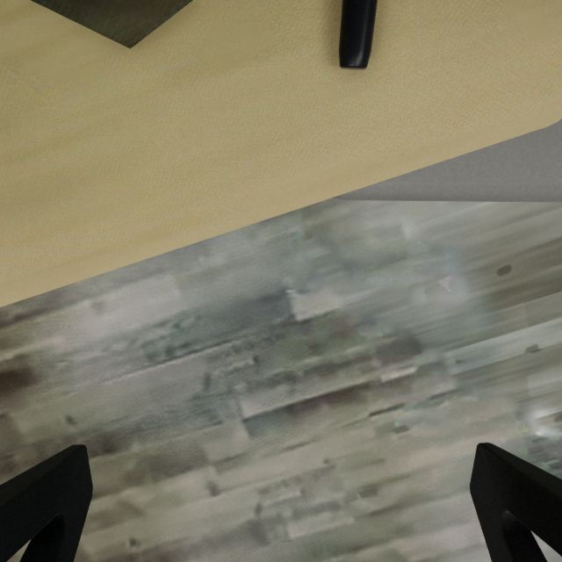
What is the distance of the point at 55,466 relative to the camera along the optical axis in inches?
3.66

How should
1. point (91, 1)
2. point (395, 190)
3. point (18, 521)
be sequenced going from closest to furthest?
point (18, 521), point (91, 1), point (395, 190)

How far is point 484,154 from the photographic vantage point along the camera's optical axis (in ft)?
2.55

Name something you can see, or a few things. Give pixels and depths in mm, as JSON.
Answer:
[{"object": "marker", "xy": [356, 56], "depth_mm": 234}]

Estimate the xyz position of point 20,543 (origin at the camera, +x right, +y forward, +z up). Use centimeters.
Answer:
(-4.4, 8.1, -4.5)

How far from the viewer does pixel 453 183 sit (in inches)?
31.21

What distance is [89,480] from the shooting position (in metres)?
0.11

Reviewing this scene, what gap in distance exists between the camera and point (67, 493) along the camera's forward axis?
3.86 inches

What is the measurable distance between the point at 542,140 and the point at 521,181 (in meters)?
0.07

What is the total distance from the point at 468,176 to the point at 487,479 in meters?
0.77

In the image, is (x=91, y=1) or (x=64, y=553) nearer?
(x=64, y=553)

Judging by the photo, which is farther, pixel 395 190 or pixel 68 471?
pixel 395 190

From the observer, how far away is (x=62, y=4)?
156mm

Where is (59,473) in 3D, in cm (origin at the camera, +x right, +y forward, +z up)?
(-4.4, 9.4, -3.8)

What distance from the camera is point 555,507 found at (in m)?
0.08

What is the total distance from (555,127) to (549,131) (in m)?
0.01

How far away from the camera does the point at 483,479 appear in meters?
0.11
